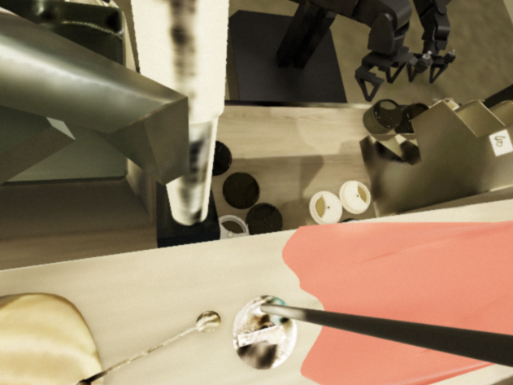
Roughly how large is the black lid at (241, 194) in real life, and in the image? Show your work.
True span ≈ 9.1 cm
Edge pixels: (241, 171), (241, 209)
Apparent span = 209 - 171 = 38 px
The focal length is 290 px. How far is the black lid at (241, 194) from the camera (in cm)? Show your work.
Distance from the camera = focal length * true span / apparent span = 290 * 9.1 / 38 = 69.4 cm
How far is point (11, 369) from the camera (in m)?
0.272
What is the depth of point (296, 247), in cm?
23.2
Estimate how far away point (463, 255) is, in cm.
19.7
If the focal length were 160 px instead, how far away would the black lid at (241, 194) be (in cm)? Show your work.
Distance from the camera = focal length * true span / apparent span = 160 * 9.1 / 38 = 38.3 cm
